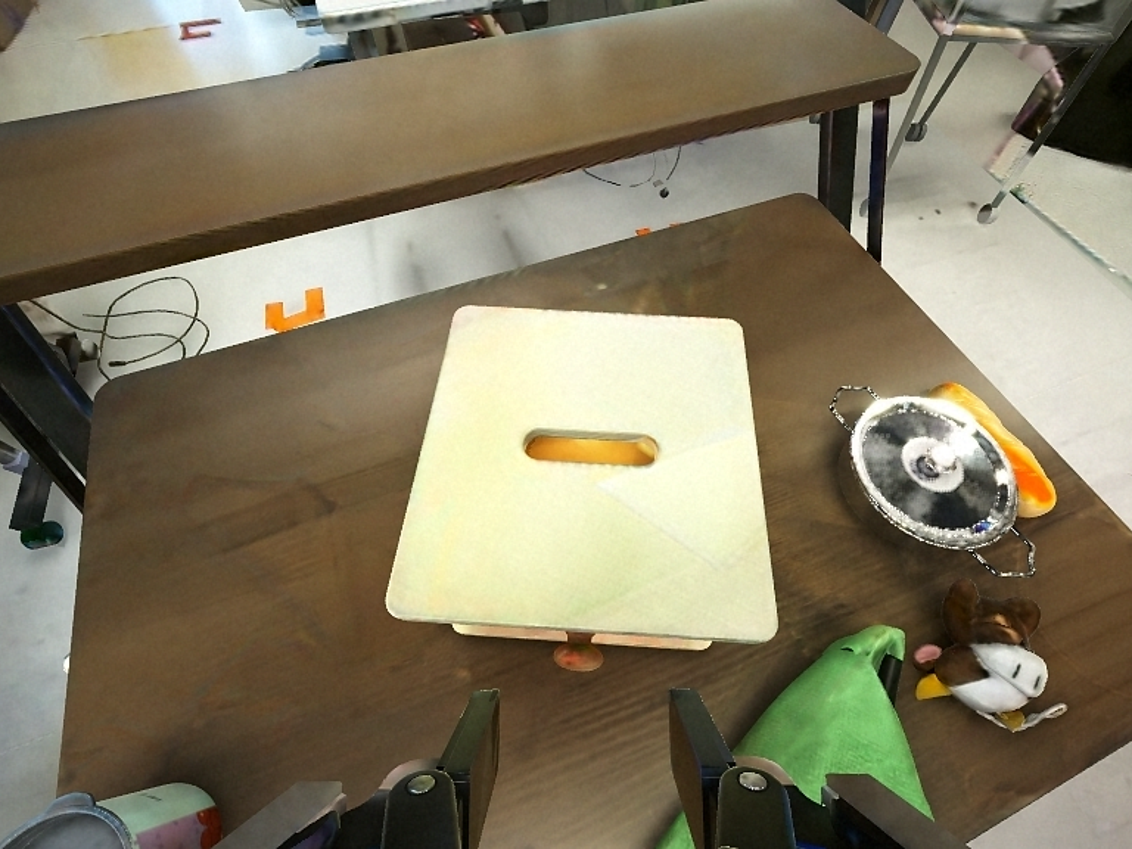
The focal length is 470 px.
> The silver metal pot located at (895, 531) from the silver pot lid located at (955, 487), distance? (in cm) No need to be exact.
approximately 4 centimeters
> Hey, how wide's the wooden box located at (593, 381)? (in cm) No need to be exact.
approximately 15 centimeters
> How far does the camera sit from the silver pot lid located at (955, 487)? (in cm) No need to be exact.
approximately 29 centimeters
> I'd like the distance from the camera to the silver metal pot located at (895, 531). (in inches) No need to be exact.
approximately 11 inches
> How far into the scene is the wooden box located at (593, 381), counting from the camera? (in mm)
approximately 223 millimeters
